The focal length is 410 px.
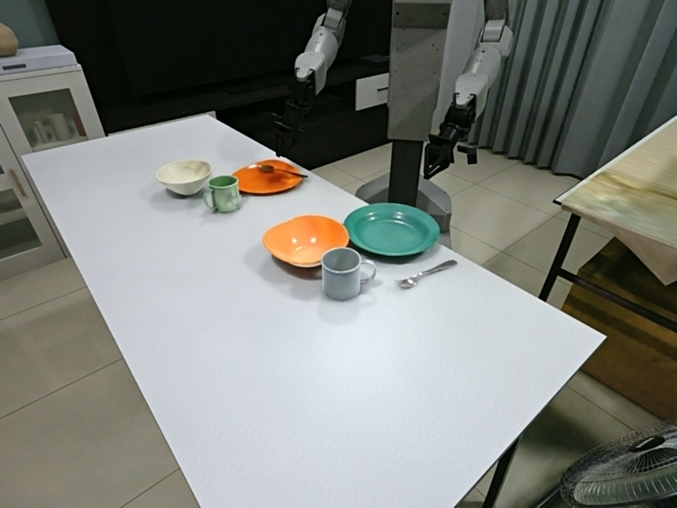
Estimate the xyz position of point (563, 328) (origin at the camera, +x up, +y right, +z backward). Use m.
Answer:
(-0.149, 0.452, -0.824)

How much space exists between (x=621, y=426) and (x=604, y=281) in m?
0.521

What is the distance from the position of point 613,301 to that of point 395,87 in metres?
1.027

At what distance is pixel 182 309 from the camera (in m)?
0.869

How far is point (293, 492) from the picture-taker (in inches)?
22.60

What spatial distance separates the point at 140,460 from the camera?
136.7cm

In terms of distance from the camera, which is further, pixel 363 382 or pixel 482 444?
pixel 363 382

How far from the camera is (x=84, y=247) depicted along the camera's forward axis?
1053mm

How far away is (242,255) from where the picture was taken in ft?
3.360

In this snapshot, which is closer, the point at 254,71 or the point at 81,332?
the point at 81,332

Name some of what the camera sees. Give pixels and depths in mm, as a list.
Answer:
- green mug [226,199]: 1165 mm
- flat white box [31,63]: 1808 mm
- grey mug [341,266]: 933 mm
- orange bowl [289,237]: 1038 mm
- teal green plate [366,222]: 1127 mm
- floor fan [656,472]: 954 mm

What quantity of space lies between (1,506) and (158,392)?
105.1 cm

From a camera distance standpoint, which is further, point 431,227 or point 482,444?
point 431,227

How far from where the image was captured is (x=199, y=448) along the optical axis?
625 mm

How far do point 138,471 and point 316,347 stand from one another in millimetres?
978

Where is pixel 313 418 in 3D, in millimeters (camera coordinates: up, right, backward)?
(-267, -40, -665)

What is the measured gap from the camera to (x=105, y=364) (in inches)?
66.24

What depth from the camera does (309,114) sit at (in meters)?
2.979
